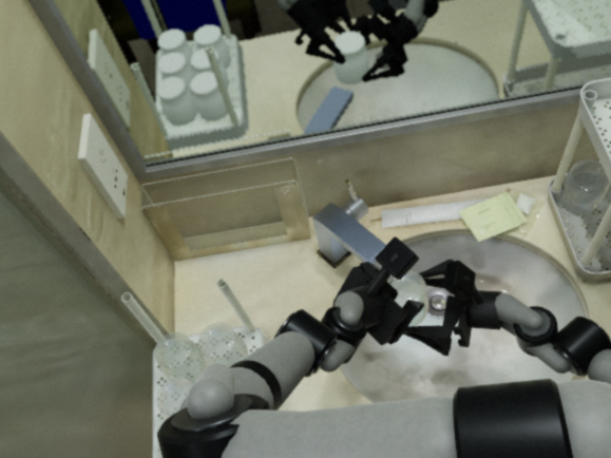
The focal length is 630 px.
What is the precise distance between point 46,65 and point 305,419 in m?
0.587

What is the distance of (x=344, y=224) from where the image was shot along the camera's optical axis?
1.062 m

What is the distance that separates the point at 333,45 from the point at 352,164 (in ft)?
0.870

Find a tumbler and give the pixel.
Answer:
[579,191]

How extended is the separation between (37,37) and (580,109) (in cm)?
77.1

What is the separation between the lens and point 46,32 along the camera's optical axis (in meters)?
0.807

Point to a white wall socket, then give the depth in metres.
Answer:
[110,167], 0.923 metres

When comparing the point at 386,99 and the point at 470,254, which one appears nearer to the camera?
the point at 386,99

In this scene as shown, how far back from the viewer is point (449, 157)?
112.6 cm

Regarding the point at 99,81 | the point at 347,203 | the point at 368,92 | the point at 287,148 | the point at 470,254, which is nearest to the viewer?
the point at 99,81

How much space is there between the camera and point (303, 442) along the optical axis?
1.364 feet

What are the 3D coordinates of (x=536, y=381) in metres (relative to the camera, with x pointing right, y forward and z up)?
(0.142, 0.389, -0.094)

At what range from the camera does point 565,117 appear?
1069 millimetres

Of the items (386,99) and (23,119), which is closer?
(23,119)

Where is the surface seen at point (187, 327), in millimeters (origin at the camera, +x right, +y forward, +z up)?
(-215, 1146, -179)

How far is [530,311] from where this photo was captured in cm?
87.8

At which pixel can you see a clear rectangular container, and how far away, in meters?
(246, 198), 1.076 meters

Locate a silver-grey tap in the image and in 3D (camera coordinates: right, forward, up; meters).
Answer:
[345, 242], at (0.066, 1.044, -0.022)

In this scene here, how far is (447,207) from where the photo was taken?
1.193 metres

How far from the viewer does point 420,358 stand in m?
1.208

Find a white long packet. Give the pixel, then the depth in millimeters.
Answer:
[403, 215], 1197 millimeters

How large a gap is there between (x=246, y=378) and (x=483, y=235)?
27.53 inches

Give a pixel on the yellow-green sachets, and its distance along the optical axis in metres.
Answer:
(495, 208), 1.168 metres
